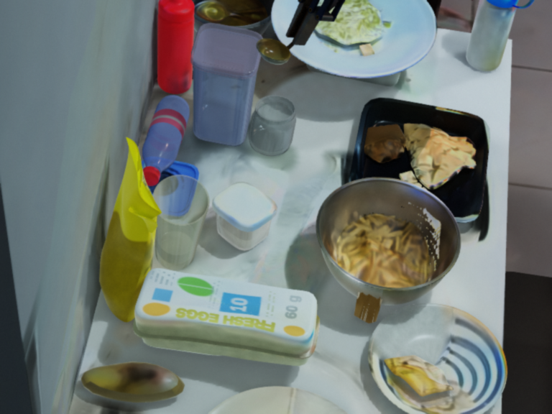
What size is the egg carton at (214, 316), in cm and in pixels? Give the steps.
True span ≈ 25.5 cm
Endpoints: (136, 304), (318, 332)
Span in pixels = √((318 − 136)² + (332 − 304)²) = 184 px
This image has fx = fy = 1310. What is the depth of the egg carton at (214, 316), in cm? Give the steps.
Depth = focal length × true span ÷ span in pixels = 1310 × 25.5 ÷ 184 = 181.5 cm
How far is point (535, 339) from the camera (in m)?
2.37
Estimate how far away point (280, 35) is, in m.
2.14
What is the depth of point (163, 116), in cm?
207.9
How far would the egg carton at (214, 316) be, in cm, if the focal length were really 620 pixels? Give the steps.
Depth = focal length × true span ÷ span in pixels = 620 × 25.5 ÷ 184 = 85.9 cm
